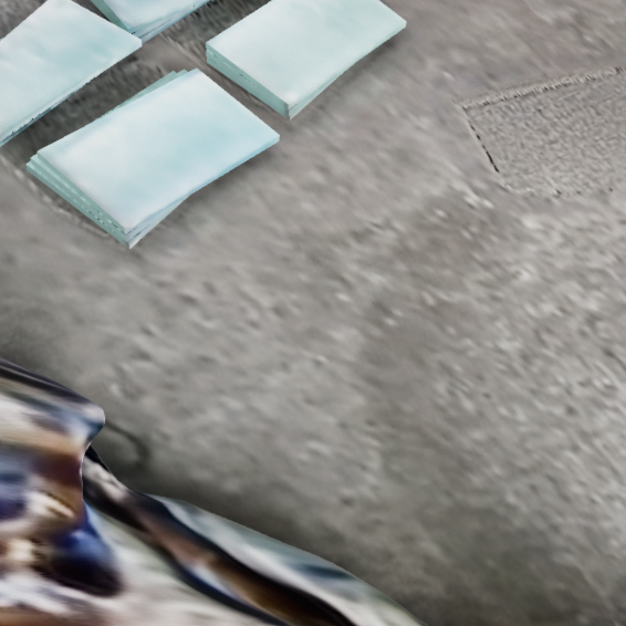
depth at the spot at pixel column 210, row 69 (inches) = 24
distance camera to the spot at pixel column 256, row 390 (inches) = 21
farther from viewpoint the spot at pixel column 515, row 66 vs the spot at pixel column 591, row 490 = spot at pixel column 515, row 66
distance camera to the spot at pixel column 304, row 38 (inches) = 24
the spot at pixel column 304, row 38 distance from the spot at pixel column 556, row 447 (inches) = 8
